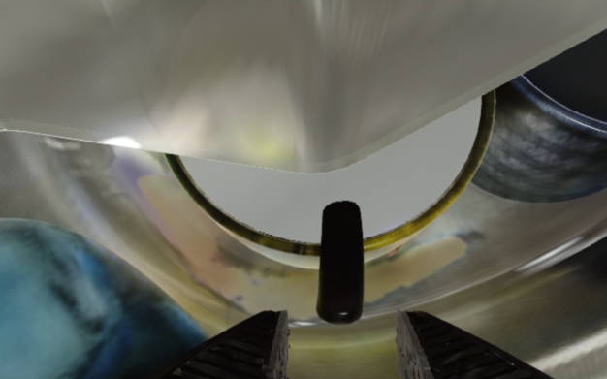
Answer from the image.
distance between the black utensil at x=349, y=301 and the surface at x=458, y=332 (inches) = 1
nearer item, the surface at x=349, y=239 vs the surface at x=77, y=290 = surface at x=77, y=290
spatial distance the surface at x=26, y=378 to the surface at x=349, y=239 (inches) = 3
